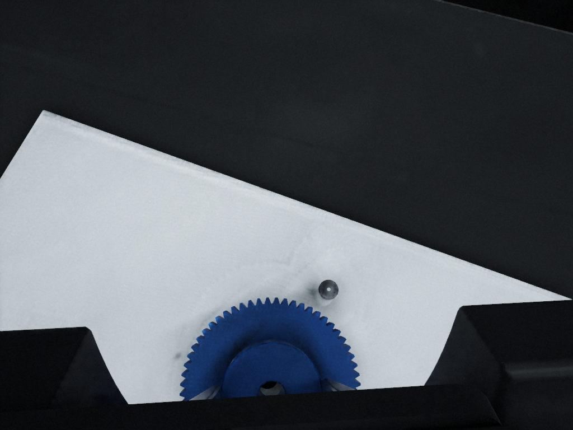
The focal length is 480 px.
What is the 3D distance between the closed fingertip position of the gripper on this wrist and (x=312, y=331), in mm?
26

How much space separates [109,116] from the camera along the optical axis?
23.4cm

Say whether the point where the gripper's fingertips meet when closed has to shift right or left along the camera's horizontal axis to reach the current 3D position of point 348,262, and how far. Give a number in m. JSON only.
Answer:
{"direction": "right", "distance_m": 0.033}

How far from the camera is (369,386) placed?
0.193 meters

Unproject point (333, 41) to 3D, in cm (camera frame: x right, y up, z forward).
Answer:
(2.5, 9.2, 25.4)

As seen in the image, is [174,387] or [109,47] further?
[109,47]

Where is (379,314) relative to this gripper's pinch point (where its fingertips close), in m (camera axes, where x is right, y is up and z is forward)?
(0.045, 0.017, 0.045)

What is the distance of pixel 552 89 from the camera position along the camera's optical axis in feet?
0.820

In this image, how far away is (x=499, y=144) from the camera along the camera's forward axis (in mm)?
238

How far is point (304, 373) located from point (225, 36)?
0.179 metres

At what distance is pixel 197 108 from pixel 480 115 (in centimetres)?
14.3

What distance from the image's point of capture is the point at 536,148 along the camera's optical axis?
0.781 ft

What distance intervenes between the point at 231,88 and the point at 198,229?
7.8 centimetres

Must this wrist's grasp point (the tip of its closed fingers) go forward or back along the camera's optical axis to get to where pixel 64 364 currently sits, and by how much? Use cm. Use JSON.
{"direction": "back", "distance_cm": 11.1}

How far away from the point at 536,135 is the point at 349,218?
0.350 ft

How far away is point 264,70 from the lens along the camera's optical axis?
0.808 feet

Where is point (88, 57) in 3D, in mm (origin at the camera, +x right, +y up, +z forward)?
(-101, 81, 245)

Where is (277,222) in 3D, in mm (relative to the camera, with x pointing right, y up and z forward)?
(-4, -3, 213)

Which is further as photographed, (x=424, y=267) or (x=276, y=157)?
(x=276, y=157)

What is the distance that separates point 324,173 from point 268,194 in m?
0.031

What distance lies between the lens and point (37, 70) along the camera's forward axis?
24.1 cm

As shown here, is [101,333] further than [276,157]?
No

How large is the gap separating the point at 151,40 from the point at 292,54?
74mm

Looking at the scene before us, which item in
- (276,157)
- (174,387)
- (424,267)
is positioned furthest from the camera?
(276,157)

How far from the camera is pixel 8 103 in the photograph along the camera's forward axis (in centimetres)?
23.4

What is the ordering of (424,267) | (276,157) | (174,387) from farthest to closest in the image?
(276,157), (424,267), (174,387)

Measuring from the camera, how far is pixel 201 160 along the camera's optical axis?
0.228m
